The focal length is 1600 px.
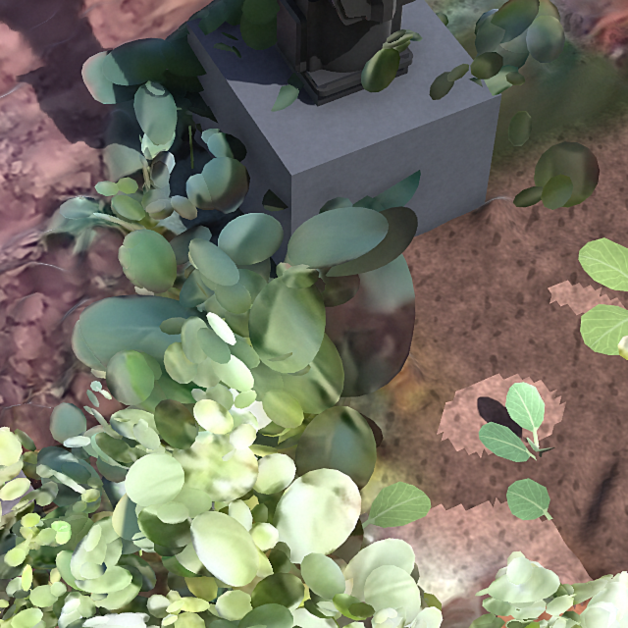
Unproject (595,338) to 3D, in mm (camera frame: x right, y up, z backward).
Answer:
(162, -14, -922)

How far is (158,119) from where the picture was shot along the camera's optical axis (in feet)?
3.208

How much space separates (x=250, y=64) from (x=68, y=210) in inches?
5.79

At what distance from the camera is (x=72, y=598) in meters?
0.775

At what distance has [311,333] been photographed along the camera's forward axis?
0.835 meters

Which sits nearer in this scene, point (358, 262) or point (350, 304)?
point (358, 262)

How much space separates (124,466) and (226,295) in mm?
106

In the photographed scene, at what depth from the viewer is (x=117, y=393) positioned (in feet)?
2.815

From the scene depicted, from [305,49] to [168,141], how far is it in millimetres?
112

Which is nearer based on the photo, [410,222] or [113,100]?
[410,222]

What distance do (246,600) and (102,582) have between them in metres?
0.073

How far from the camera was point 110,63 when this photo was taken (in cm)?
99.8

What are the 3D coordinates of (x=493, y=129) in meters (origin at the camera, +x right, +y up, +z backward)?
(0.108, 0.112, -0.966)

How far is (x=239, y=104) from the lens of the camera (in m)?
0.941

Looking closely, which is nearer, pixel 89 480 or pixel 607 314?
pixel 89 480

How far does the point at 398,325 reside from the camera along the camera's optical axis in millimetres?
894

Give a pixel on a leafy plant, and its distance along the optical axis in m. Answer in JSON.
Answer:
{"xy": [176, 84], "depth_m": 0.996}

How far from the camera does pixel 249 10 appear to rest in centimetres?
91.3
